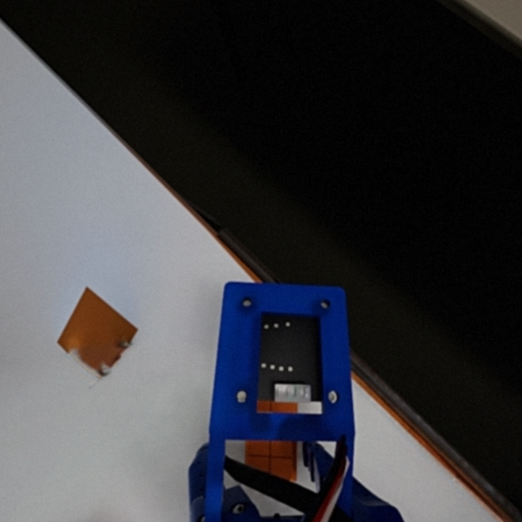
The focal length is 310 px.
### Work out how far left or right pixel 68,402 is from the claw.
Best guess: 15.1 centimeters left.

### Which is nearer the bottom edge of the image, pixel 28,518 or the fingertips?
Pixel 28,518 is nearer the bottom of the image than the fingertips.

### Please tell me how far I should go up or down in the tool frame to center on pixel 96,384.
Shift 1.3 centimeters up.

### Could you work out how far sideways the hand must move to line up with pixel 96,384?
That's 13.1 centimeters left.

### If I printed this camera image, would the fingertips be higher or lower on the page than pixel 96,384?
The fingertips are lower in the camera image.

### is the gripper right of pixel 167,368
Yep

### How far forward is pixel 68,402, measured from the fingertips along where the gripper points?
5.0 centimeters in the pointing direction.

